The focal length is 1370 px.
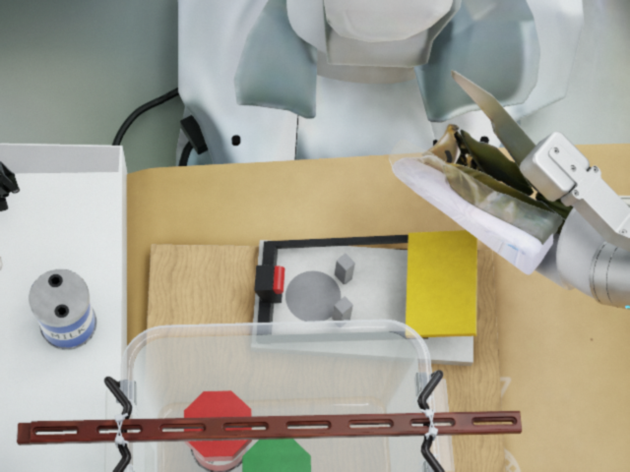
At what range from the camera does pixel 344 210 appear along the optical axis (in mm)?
1387

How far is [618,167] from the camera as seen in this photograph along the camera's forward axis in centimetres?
141.5

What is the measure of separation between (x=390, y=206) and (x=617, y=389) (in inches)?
11.39

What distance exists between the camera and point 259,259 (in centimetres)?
133.5

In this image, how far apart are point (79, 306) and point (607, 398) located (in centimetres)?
50.9

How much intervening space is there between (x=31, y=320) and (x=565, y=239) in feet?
1.658

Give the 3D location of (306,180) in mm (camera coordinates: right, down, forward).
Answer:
(-9, -57, 1399)

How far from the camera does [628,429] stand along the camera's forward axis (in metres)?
1.301

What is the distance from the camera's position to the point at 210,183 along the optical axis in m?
1.395

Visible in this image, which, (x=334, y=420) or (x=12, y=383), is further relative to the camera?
(x=12, y=383)

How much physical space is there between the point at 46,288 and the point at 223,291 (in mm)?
186

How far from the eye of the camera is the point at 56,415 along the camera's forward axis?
1.252 m

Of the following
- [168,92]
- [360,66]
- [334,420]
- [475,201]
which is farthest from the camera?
[168,92]

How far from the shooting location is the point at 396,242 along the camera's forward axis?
130.6 centimetres

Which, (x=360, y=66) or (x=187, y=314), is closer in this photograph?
(x=187, y=314)

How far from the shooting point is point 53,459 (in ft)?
4.052

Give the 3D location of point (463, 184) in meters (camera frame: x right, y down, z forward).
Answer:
(0.132, -0.046, 1.217)
